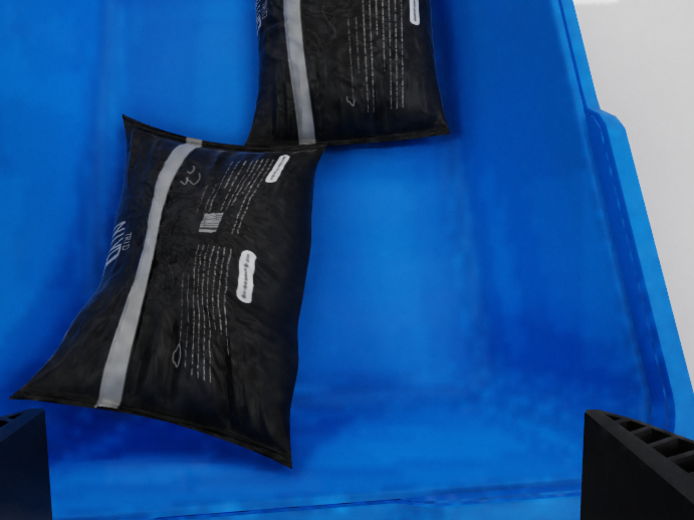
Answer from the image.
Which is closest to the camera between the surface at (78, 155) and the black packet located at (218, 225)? black packet located at (218, 225)
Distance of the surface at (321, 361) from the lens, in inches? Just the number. 8.8
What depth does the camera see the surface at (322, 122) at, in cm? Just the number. 23.7
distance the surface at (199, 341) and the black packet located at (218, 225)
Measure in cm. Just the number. 4.4
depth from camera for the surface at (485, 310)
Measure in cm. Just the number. 22.8
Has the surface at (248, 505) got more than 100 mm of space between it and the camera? yep
